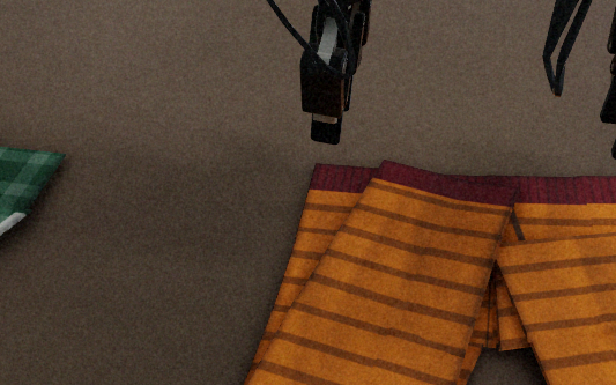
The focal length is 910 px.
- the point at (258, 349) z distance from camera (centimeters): 60.1
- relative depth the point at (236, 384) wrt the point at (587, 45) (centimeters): -25.1
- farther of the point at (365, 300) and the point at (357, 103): point at (357, 103)
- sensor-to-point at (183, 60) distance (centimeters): 86.3
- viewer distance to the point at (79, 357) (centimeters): 61.3
